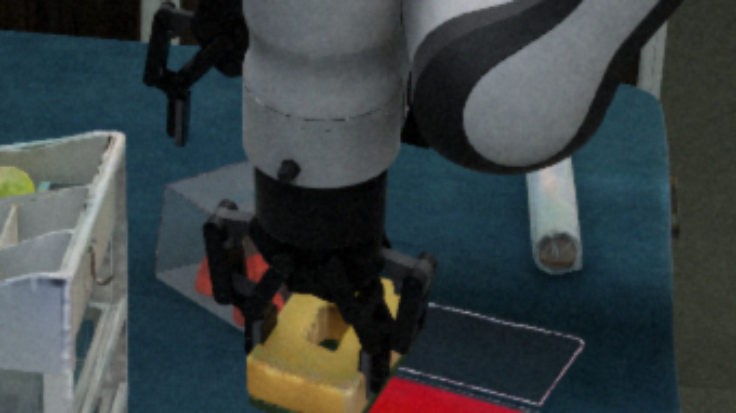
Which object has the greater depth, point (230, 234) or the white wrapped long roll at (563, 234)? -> white wrapped long roll at (563, 234)
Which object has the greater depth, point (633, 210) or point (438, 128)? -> point (633, 210)
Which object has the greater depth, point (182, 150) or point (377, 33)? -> point (182, 150)
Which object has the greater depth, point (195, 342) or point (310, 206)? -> point (195, 342)
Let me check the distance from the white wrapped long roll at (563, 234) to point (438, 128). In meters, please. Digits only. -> 0.74
